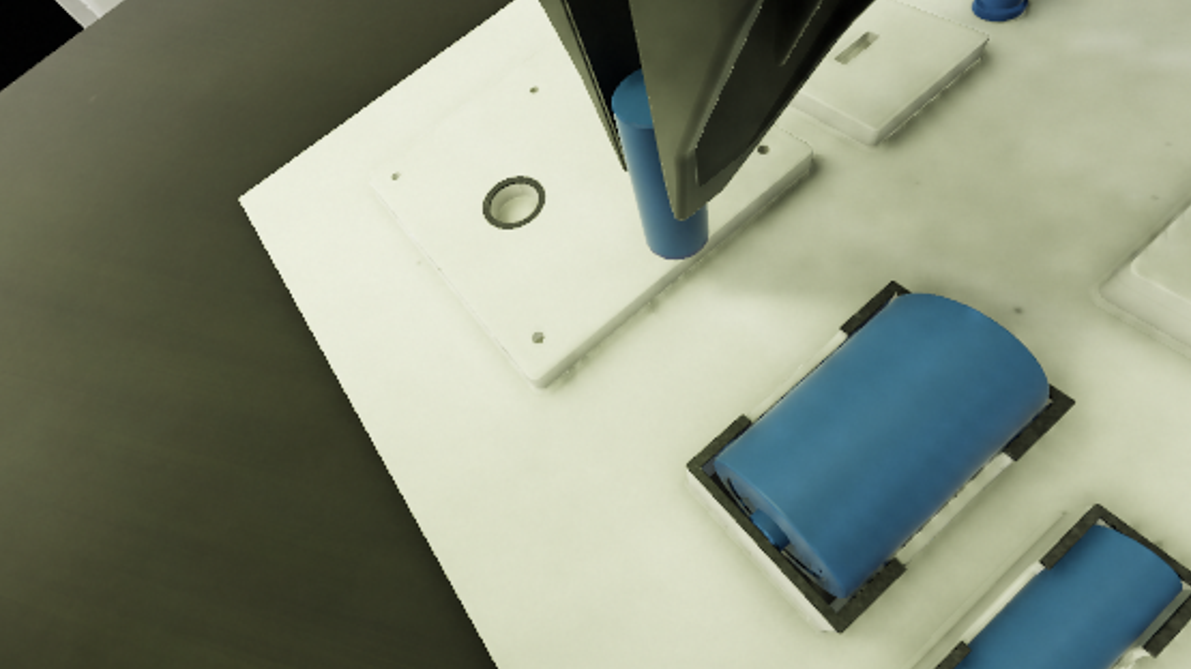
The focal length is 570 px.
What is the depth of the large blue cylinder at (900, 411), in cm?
11.1
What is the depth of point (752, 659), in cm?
12.1
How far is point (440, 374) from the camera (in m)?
0.18
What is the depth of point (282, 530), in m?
0.17
